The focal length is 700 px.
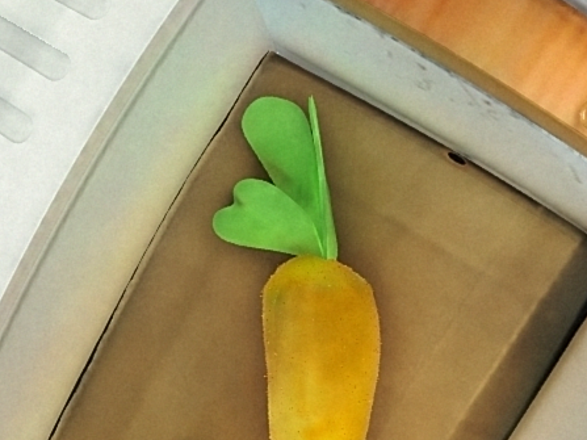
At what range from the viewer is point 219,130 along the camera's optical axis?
25.8 cm

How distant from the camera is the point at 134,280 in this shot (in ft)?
0.855

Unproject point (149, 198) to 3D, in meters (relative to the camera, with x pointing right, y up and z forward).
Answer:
(-0.049, 0.008, 0.234)

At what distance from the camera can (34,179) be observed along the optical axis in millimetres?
169

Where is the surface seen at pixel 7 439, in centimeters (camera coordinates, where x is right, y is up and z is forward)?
(-10.1, -7.2, 22.0)

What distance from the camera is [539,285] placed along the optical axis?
9.11 inches

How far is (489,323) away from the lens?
23.5cm

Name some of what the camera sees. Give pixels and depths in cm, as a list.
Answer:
- yellow carrot (339, 357): 21.0 cm

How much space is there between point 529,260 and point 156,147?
0.130 m

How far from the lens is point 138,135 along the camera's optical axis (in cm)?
19.8

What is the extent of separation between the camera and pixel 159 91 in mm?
194

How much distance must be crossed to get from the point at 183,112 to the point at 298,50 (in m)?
0.052

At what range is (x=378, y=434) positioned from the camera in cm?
23.7
